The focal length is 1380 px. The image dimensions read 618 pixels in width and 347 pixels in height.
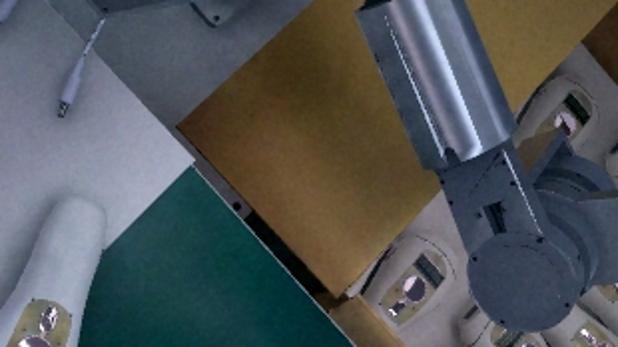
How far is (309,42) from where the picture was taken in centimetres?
112.8

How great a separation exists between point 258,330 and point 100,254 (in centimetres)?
14.8

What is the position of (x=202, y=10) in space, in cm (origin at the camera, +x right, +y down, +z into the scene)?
(-11.0, -16.7, 143.2)

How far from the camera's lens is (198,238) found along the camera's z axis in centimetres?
107.8

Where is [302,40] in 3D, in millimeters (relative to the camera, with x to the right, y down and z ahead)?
(-6, -108, 1126)

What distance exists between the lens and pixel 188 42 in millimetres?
1434

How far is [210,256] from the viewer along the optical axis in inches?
42.52

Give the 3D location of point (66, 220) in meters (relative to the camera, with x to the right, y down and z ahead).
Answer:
(-0.175, 0.034, 1.003)

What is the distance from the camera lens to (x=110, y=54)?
1.400 m

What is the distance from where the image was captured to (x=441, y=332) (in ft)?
4.734

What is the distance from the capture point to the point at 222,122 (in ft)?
3.577

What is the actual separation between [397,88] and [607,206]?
175 mm

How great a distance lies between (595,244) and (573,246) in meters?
0.036

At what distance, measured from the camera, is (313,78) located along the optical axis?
1.123 meters

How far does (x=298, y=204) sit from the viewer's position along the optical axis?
109.7cm
